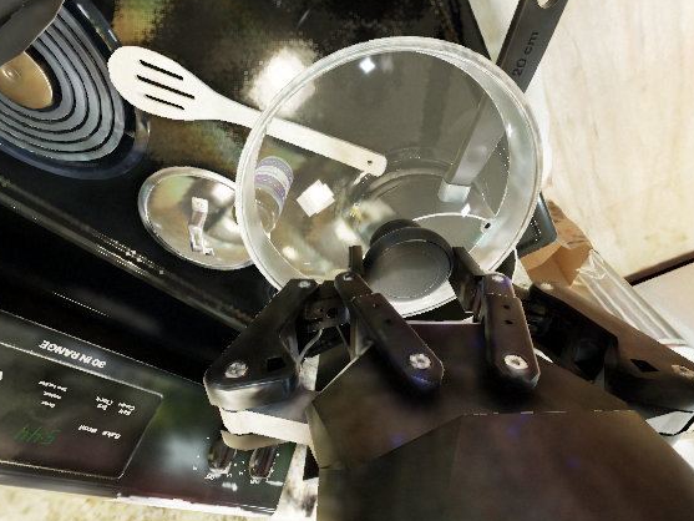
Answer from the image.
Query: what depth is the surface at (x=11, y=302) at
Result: 39.0 cm.
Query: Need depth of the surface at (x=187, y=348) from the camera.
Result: 49.4 cm.
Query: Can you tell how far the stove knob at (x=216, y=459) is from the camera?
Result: 41.6 cm.
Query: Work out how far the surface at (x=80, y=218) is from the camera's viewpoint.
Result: 43.2 cm.
